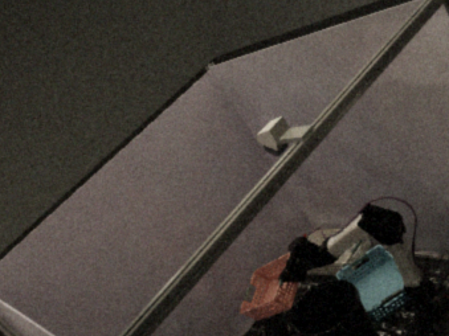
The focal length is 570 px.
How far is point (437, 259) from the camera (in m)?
2.10
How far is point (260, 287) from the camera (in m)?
2.39
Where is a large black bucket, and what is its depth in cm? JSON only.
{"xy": [335, 300], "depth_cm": 194.3}
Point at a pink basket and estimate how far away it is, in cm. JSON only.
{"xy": [273, 304], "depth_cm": 212.2}
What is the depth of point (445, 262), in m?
2.07
